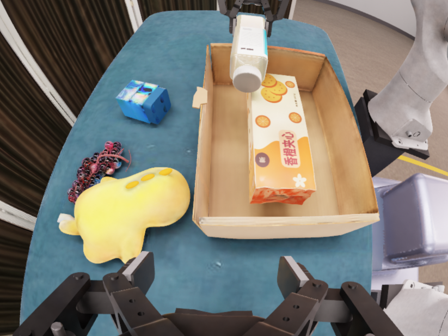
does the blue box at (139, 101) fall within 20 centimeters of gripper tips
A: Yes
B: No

B

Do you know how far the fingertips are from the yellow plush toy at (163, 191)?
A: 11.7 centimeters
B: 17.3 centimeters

B

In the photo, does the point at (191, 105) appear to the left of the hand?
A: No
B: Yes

B

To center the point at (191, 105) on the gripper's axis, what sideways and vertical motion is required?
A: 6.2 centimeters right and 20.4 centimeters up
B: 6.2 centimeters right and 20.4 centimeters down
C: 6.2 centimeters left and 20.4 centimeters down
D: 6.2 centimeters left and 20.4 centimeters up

D

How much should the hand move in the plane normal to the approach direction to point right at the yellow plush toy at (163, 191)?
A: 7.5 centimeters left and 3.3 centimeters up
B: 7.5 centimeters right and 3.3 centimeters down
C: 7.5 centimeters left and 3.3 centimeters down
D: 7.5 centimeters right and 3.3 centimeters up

A

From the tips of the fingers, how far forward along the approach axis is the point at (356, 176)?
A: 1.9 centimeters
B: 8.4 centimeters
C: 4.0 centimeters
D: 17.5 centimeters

D

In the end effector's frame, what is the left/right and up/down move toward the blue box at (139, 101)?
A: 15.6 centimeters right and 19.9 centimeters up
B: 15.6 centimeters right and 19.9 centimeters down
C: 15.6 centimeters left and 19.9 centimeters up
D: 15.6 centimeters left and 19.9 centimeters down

C

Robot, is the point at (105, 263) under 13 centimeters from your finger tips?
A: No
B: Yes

A

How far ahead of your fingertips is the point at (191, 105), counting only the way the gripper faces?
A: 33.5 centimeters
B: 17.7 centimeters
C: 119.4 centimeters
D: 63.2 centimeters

A

